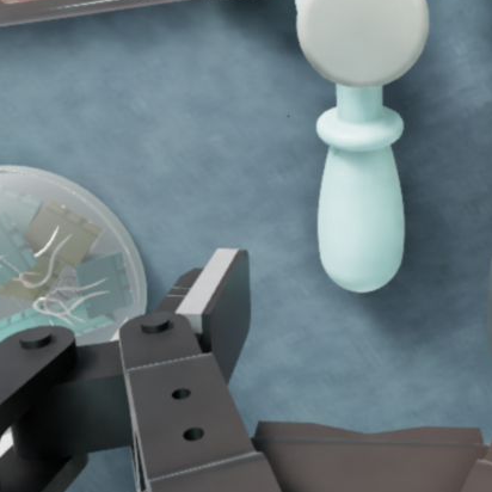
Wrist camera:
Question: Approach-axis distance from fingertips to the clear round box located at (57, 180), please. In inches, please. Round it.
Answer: The axial distance from the jaws to the clear round box located at (57, 180) is 4 inches.

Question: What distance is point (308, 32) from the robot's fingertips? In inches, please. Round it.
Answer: The gap between the jaw tips and point (308, 32) is about 3 inches.

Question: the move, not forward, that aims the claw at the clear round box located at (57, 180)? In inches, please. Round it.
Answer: The lateral and vertical move bringing the gripper in line with the clear round box located at (57, 180) is 5 inches to the left and 0 inches up.

